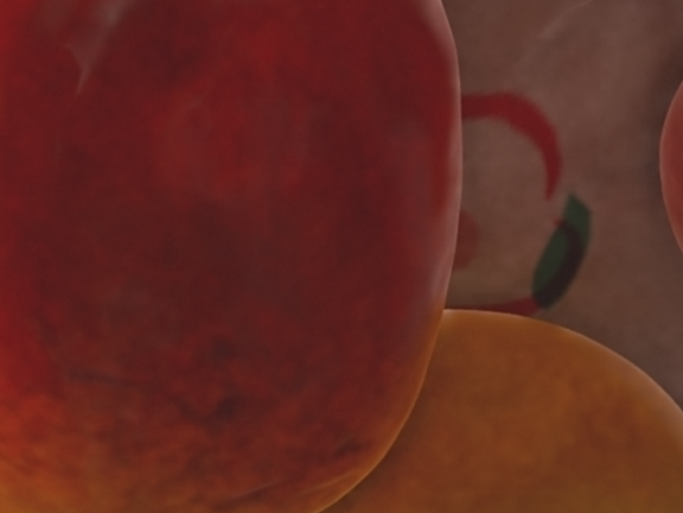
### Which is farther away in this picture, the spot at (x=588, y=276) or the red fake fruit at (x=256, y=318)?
spot at (x=588, y=276)

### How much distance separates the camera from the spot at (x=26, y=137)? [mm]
103

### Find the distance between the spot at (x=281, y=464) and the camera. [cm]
12.3

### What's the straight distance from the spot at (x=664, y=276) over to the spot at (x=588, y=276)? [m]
0.010

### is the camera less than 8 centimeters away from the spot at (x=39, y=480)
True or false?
false

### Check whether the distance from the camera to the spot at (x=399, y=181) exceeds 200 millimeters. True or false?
false

